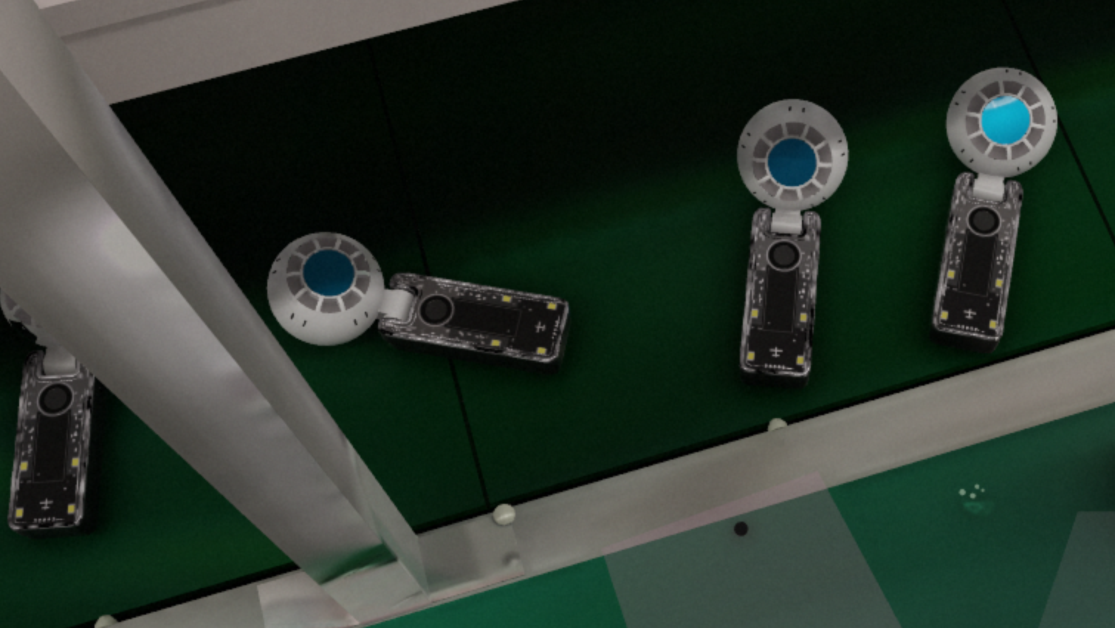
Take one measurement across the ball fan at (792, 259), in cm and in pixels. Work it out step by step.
Real size ≈ 16.7 cm
Edges: (792, 99), (792, 388)
Apparent size = 388 - 99 = 289 px
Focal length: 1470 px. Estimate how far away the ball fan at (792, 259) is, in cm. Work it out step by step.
Distance from the camera = focal length × real size / apparent size = 1470 × 16.7 / 289 = 84.9 cm
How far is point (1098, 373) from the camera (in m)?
0.868
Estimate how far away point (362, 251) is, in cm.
84.6
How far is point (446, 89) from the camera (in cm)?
94.7
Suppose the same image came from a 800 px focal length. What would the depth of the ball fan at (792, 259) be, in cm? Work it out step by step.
Distance from the camera = focal length × real size / apparent size = 800 × 16.7 / 289 = 46.2 cm
